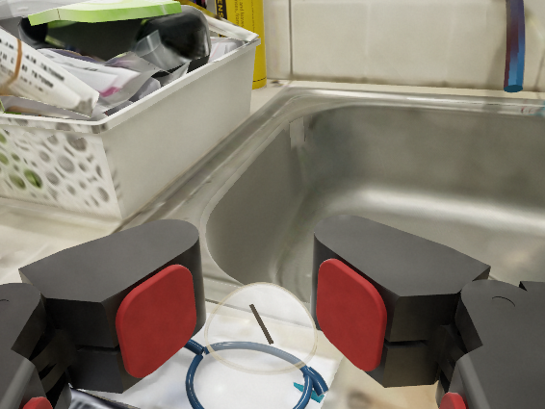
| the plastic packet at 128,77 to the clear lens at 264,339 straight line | 23 centimeters |
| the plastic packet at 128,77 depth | 31 centimeters |
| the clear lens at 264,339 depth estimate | 16 centimeters |
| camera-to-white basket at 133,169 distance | 30 centimeters |
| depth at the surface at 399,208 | 54 centimeters |
